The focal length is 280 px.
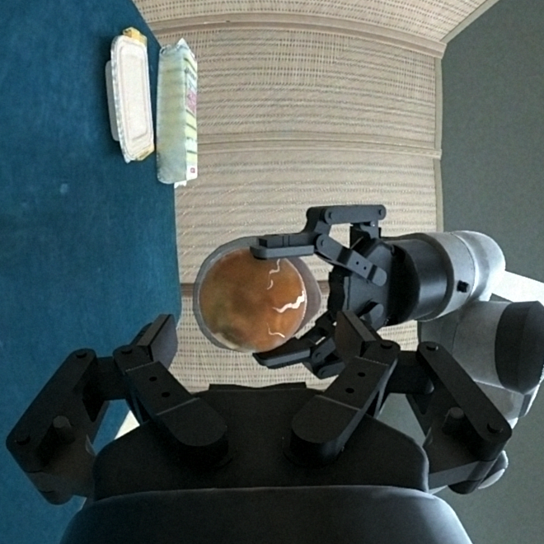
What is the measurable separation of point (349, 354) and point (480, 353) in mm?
215

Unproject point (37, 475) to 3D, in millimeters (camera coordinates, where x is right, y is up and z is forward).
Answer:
(-60, -55, 42)

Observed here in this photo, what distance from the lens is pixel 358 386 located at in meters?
0.073

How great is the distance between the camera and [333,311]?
21.7 cm

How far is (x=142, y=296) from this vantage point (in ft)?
1.582

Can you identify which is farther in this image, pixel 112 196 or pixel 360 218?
pixel 112 196

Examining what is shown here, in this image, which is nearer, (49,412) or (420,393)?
(49,412)

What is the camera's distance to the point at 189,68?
1.620 feet

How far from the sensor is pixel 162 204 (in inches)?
23.64

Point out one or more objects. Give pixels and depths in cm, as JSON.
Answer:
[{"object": "white rectangular container", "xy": [133, 96], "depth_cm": 32.9}]

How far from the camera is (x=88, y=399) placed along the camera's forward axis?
0.089 metres

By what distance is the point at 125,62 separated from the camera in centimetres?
28.2

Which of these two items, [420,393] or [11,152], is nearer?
[420,393]

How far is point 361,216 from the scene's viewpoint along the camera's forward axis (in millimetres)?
193

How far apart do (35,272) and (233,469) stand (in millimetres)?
263

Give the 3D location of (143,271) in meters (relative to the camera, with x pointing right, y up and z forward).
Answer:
(-0.239, -0.001, 0.489)

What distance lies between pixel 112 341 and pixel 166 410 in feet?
1.195

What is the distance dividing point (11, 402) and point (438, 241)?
1.315 feet
